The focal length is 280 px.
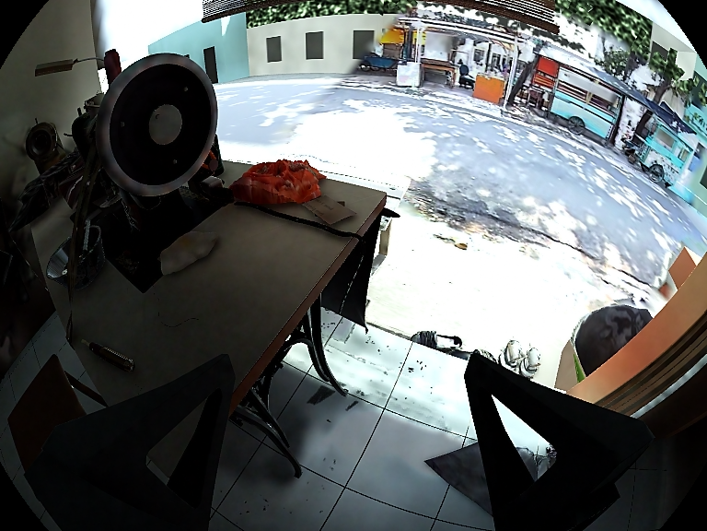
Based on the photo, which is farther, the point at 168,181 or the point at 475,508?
the point at 475,508

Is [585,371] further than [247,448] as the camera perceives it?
Yes

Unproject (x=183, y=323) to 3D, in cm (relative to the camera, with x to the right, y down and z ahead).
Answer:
(-15.0, 5.1, 21.2)

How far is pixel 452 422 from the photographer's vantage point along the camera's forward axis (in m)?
0.801

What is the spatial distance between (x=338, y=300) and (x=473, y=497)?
761 mm

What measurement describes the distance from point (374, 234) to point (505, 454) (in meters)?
0.377

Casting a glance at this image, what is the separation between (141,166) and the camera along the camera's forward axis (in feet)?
0.635

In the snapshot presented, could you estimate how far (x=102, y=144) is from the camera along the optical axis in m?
0.141

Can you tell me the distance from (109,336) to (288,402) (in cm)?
77.3

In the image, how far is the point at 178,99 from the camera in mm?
198

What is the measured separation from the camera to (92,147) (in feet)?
0.560

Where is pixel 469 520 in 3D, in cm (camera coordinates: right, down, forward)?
(35.4, 77.9, 54.5)

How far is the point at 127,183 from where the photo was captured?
0.588 feet

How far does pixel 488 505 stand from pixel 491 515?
1.65 inches

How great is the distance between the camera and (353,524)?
1.849ft

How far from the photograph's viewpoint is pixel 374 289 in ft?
4.506

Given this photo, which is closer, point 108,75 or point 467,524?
point 108,75

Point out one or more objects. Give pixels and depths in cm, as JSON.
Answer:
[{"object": "hand wheel", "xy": [161, 155], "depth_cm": 21.1}, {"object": "red-orange cloth", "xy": [275, 181], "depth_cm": 33.6}, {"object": "amber handled screwdriver", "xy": [108, 355], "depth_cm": 16.5}, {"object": "thin black cord", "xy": [330, 230], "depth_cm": 29.9}, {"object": "brown cardboard card", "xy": [326, 208], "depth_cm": 33.5}]
